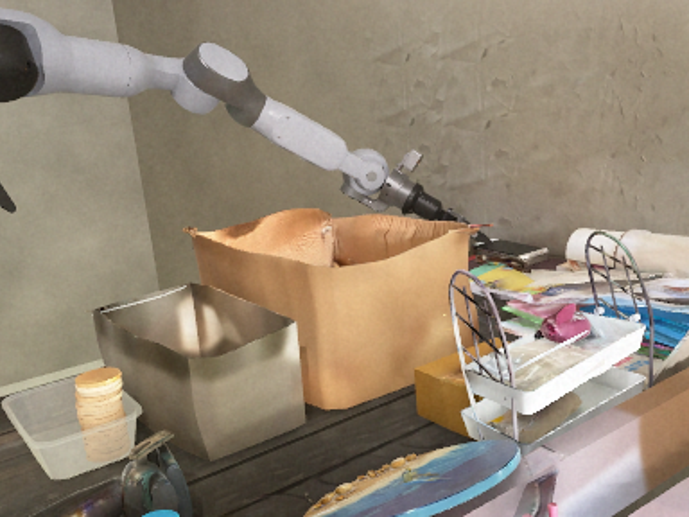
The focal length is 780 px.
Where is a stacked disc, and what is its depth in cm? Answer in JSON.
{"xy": [97, 381], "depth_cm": 85.5}
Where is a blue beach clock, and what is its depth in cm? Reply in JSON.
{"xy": [433, 480], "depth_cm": 67.5}
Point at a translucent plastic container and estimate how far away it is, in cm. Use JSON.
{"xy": [85, 449], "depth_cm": 84.5}
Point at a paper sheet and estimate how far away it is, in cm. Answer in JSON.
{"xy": [673, 286], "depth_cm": 111.8}
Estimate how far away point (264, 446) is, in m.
0.894
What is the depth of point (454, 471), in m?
0.683
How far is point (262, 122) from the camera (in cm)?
145.4
